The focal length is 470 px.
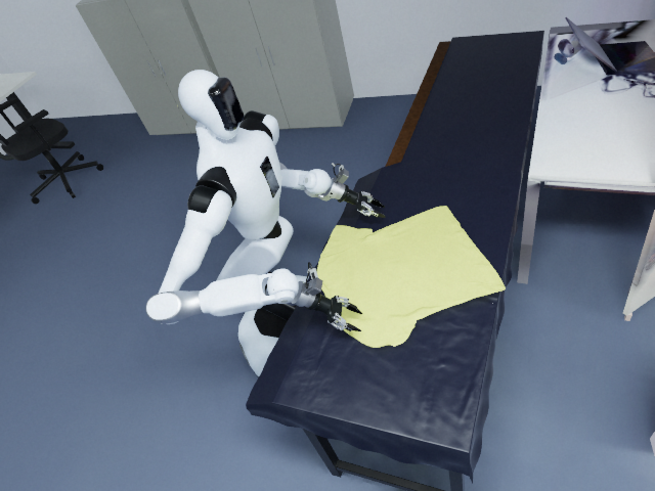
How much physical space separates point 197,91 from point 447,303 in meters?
1.033

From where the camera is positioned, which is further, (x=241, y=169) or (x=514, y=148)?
(x=514, y=148)

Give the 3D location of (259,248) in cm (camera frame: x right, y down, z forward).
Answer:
(-26.2, 1.0, 181.9)

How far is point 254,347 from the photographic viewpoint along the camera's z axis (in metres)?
2.202

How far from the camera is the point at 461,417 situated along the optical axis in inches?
51.99

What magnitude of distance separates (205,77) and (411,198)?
0.971 m

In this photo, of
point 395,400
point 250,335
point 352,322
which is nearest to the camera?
point 395,400

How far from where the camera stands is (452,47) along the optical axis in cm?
278.4

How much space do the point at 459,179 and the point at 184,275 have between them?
1192mm

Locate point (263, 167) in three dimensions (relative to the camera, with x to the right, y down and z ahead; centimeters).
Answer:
(-21.3, -26.1, 157.5)

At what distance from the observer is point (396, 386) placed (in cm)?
142.8

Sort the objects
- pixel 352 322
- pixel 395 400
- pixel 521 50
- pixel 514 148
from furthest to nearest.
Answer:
pixel 521 50 → pixel 514 148 → pixel 352 322 → pixel 395 400

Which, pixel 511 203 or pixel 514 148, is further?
pixel 514 148

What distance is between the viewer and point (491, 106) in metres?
2.294

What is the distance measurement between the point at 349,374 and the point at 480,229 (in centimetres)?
74.7

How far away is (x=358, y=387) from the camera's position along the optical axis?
57.17 inches

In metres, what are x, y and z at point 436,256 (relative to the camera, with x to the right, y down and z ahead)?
(0.400, 0.039, 1.733)

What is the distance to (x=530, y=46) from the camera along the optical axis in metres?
2.598

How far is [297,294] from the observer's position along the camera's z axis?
1.454 meters

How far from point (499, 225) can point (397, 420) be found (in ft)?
2.751

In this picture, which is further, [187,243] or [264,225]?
[264,225]

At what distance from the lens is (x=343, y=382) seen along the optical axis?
58.09 inches

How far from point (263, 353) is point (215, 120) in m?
1.157
